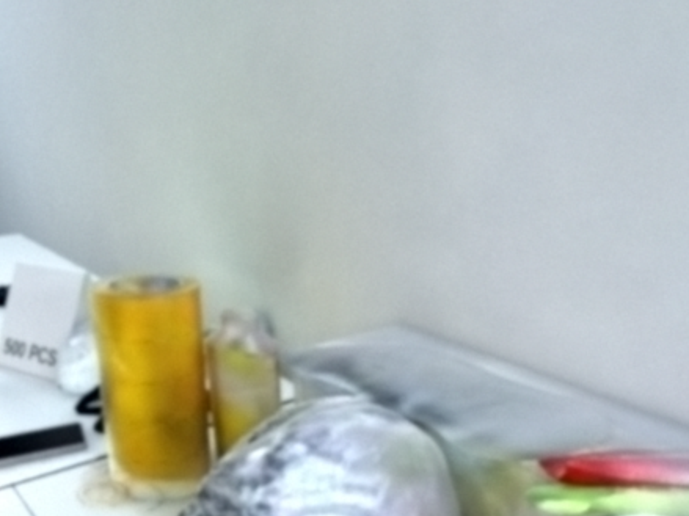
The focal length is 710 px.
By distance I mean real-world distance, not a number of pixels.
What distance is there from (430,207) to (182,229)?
2.270 ft

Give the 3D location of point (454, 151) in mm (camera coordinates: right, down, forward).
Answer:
(117, -105, 785)

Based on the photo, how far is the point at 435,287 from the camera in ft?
2.734

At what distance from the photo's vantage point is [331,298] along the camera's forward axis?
1010mm

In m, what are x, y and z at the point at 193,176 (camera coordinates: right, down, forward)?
(-0.265, -0.131, 1.310)

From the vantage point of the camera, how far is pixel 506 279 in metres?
0.744

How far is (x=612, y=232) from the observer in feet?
2.094

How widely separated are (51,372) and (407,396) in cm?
73.1

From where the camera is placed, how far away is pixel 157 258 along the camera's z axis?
1.514 m

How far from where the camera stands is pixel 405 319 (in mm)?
884

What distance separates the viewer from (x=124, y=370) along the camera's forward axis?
2.478 feet

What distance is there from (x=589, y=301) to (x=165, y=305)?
422 millimetres

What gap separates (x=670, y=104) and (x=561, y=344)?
0.767 ft

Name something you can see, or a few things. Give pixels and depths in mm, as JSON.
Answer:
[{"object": "flat grey packet", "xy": [449, 391], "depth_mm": 662}]

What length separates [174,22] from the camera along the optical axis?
127.3 centimetres
